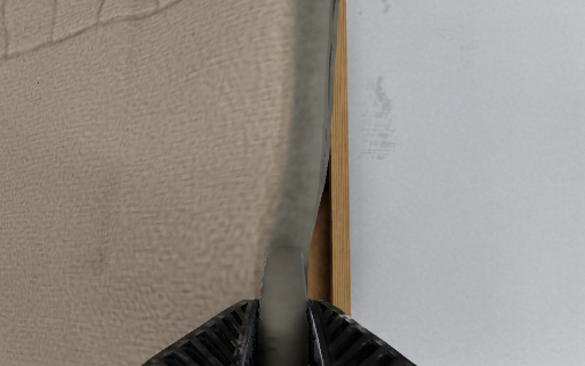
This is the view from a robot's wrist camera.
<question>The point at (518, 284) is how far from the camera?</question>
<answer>approximately 257 mm</answer>
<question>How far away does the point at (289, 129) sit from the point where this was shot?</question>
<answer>approximately 144 mm</answer>
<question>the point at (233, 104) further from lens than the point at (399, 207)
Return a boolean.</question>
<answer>false</answer>
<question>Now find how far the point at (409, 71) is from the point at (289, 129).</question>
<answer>approximately 142 mm</answer>
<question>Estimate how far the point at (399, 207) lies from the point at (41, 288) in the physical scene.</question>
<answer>approximately 164 mm</answer>
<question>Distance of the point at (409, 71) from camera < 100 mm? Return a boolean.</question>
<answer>false</answer>
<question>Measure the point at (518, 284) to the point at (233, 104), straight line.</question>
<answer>approximately 179 mm</answer>
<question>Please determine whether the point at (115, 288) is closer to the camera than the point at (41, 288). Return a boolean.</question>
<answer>true</answer>
